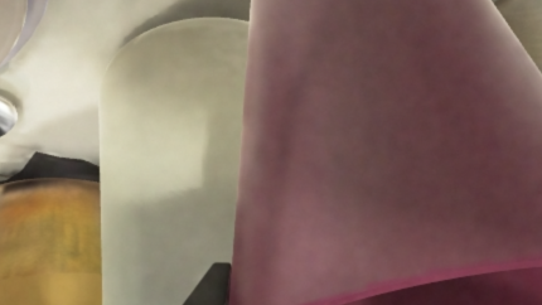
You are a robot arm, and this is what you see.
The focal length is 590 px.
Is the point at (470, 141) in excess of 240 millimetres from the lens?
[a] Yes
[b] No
b
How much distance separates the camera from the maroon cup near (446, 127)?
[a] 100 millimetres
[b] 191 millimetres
a
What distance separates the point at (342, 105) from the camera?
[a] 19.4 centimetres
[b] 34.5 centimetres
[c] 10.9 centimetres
c
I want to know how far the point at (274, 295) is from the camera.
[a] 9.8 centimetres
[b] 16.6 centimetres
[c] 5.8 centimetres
a
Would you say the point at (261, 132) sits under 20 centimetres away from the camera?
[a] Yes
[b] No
a
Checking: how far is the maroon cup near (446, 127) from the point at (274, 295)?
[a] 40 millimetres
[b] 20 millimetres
a
